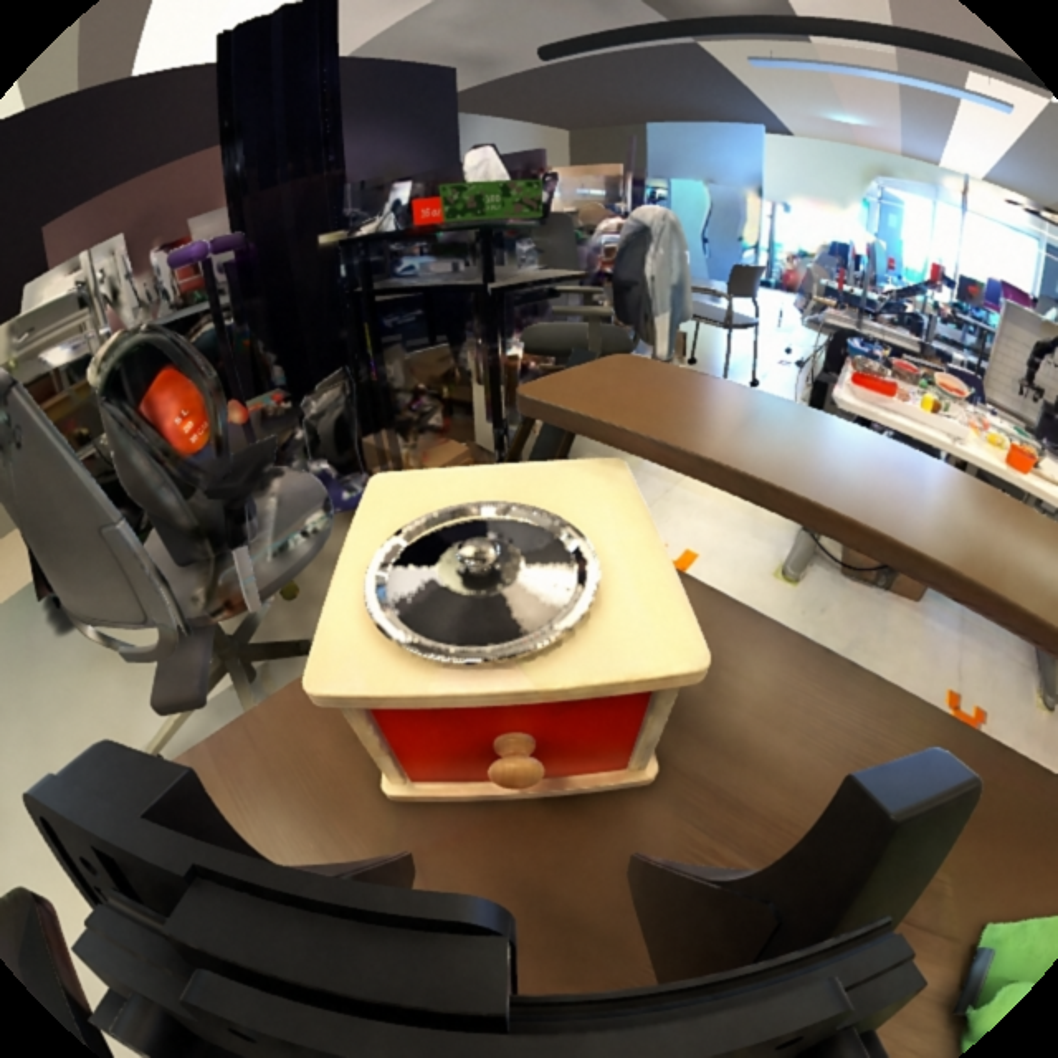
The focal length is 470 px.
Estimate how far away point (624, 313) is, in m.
1.566
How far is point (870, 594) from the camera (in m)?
1.238
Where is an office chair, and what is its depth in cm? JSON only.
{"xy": [665, 296], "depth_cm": 143.9}
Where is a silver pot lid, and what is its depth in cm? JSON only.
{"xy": [471, 567], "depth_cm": 18.8}
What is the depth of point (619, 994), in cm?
2.5
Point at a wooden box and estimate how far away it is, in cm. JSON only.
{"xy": [665, 647], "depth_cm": 16.1}
